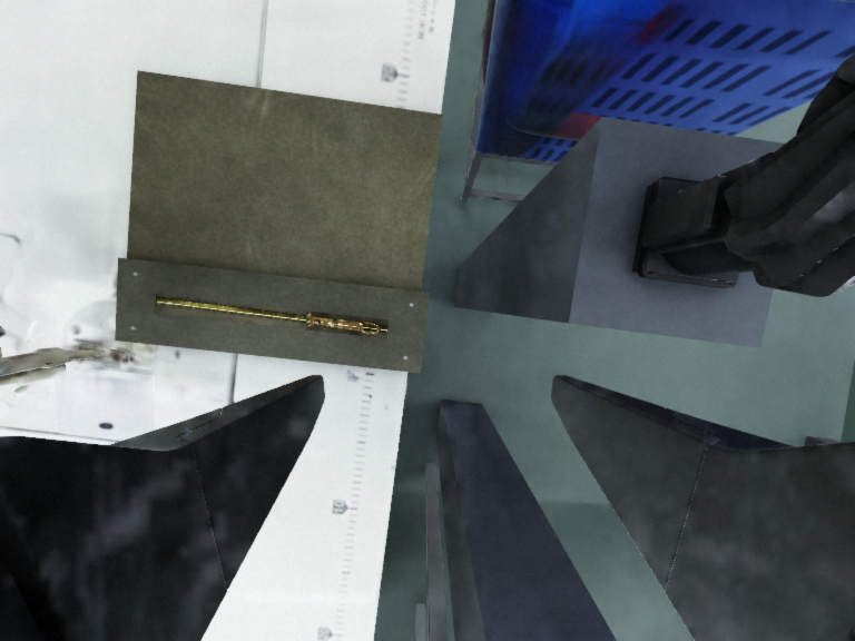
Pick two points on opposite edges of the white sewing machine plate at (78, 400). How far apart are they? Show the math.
Actual size ≈ 4.7 cm
Edge pixels: (102, 436), (108, 370)
Size in the image = √((108 - 102)² + (436 - 370)²) = 66 px
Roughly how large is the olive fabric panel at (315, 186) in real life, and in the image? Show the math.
Actual size ≈ 19.6 cm
Edge pixels: (132, 164), (431, 201)
Size in the image = √((431 - 132)² + (201 - 164)²) = 301 px
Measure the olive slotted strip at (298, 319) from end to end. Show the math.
Actual size ≈ 20.5 cm
Edge pixels: (117, 299), (425, 333)
Size in the image = √((425 - 117)² + (333 - 299)²) = 310 px
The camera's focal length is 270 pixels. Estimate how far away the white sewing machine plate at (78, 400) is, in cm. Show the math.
Distance from the camera = focal length · actual size / size in the image = 270 · 4.7 / 66 = 19.2 cm
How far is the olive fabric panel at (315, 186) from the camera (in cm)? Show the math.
Distance from the camera = focal length · actual size / size in the image = 270 · 19.6 / 301 = 17.6 cm
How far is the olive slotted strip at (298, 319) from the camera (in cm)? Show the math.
Distance from the camera = focal length · actual size / size in the image = 270 · 20.5 / 310 = 17.9 cm
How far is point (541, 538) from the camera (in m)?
0.40
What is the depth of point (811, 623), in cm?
3.8
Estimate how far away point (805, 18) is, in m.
0.23
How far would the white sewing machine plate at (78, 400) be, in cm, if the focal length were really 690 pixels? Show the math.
Distance from the camera = focal length · actual size / size in the image = 690 · 4.7 / 66 = 49.1 cm
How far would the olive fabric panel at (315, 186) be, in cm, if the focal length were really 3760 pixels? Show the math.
Distance from the camera = focal length · actual size / size in the image = 3760 · 19.6 / 301 = 244.8 cm
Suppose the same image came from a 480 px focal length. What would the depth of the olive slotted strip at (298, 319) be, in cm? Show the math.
Distance from the camera = focal length · actual size / size in the image = 480 · 20.5 / 310 = 31.7 cm
